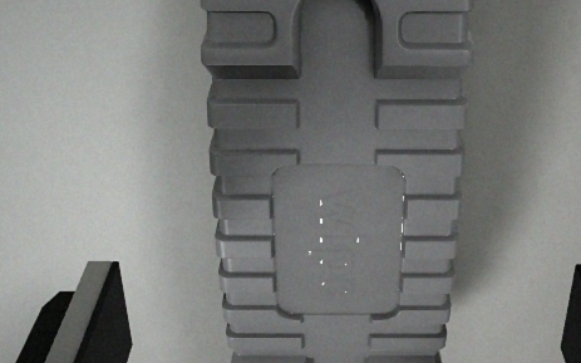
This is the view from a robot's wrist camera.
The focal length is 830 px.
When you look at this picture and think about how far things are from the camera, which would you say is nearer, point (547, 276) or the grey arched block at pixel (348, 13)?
The grey arched block at pixel (348, 13).
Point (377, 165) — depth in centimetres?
17.3 centimetres.
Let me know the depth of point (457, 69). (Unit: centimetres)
16.2 centimetres.
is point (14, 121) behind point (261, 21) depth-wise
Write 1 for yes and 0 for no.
1
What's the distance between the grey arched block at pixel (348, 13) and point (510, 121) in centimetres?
7.4 centimetres.
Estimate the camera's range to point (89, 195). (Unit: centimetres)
23.9 centimetres.
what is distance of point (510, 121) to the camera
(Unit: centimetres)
22.0 centimetres.
